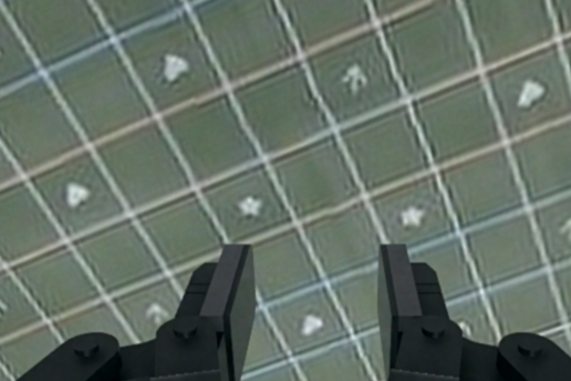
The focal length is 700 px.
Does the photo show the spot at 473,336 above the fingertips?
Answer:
No.
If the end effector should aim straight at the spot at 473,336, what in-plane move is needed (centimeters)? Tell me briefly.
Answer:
Shift 10.3 centimetres to the right and 19.4 centimetres down.
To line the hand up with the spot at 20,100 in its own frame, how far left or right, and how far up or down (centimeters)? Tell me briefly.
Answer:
You'd move 18.5 centimetres to the left and 2.2 centimetres down.
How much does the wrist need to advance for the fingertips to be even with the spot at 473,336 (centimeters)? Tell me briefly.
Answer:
Still 25.7 centimetres.
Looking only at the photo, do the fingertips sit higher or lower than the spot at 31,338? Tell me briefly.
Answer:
In the photo, the fingertips appear higher than the spot at 31,338.
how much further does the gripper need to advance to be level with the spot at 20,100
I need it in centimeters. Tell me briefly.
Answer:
25.7 centimetres ahead.
